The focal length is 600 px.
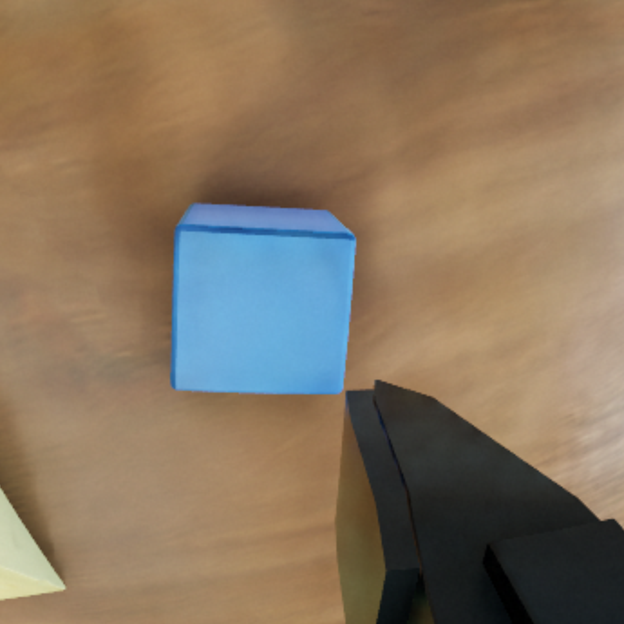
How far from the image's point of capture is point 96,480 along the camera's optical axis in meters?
0.136

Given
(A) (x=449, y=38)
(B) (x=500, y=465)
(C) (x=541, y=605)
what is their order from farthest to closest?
(A) (x=449, y=38) → (B) (x=500, y=465) → (C) (x=541, y=605)

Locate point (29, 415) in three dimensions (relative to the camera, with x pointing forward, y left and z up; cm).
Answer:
(12.9, 6.5, -2.6)

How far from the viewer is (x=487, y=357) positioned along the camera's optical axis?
0.138 m

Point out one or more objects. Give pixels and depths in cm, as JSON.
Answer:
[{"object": "blue cube", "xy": [268, 297], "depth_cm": 9.7}]

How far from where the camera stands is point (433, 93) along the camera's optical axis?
0.387ft

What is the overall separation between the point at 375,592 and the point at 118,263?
3.78 inches

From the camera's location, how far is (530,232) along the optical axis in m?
0.130

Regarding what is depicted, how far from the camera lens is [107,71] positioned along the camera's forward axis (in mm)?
108

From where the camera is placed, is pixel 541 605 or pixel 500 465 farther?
pixel 500 465

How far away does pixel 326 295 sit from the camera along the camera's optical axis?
0.098m

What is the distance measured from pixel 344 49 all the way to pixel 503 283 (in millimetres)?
63

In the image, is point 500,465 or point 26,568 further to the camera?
point 26,568

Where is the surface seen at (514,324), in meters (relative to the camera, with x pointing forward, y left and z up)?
(0.136, -0.048, -0.004)

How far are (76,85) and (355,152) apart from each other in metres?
0.059

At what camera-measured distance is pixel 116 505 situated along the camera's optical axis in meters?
0.139

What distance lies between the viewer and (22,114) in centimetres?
10.9

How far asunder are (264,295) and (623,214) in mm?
93
